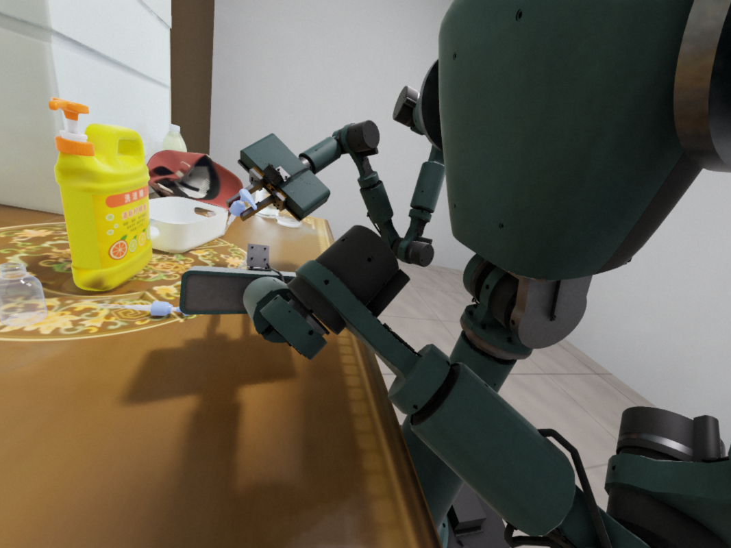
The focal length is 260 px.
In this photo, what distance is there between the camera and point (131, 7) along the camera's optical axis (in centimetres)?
69.1

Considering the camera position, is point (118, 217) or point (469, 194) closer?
point (469, 194)

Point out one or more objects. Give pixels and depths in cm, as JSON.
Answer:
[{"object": "yellow jug", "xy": [100, 223], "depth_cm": 38.7}, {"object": "white basket", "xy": [174, 225], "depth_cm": 55.9}, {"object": "blue pump cap", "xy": [159, 311], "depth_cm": 40.0}, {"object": "clear small bottle", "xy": [28, 296], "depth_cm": 33.2}]

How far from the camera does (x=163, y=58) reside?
34.18 inches

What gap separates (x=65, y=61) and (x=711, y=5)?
0.885 m

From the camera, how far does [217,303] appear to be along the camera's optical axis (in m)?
0.294

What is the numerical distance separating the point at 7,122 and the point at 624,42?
932 mm

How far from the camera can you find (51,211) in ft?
2.037

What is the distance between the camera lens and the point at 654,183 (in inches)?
7.80

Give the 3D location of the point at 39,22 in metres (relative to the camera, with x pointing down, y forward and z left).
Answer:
(-0.432, 0.495, 0.555)

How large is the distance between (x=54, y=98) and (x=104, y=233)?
16.0 cm

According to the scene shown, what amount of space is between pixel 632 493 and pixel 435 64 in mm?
559

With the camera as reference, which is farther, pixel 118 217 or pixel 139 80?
pixel 139 80

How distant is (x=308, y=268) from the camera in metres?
0.187

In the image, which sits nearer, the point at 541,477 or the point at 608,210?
the point at 541,477

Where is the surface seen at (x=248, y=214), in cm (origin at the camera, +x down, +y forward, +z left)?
(-10.1, 46.3, 19.4)

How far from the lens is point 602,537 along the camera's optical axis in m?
0.142

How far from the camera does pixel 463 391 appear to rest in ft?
0.527
